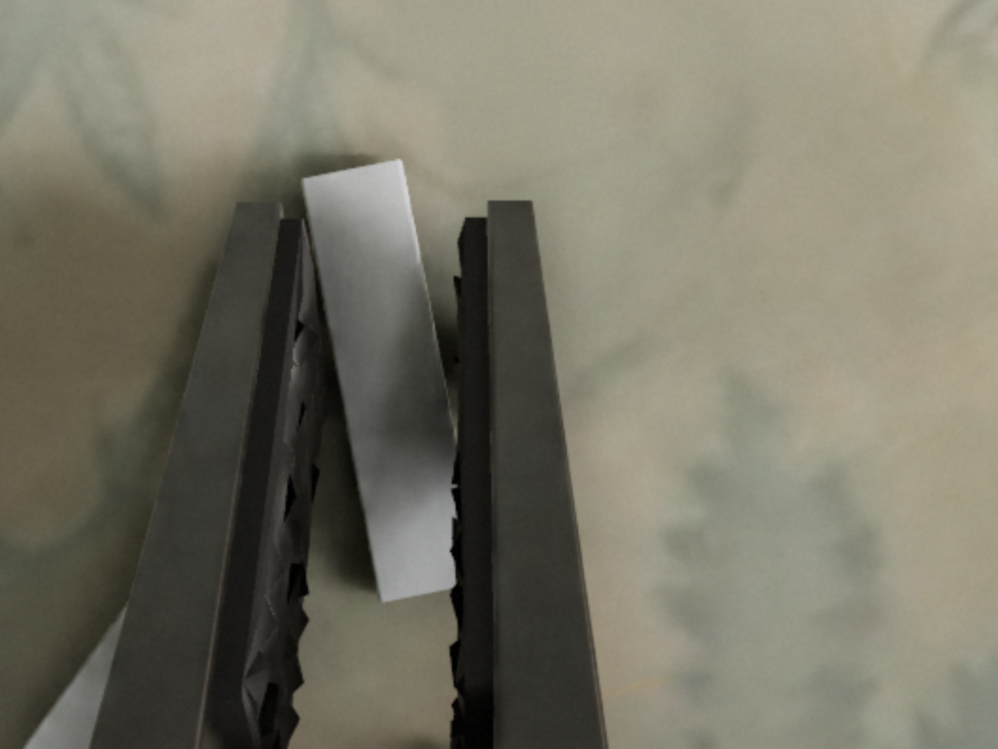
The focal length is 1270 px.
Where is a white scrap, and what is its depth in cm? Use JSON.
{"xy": [414, 538], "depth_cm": 12.4}
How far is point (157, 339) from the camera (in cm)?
13.1
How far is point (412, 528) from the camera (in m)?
0.124
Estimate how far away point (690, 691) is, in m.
0.127
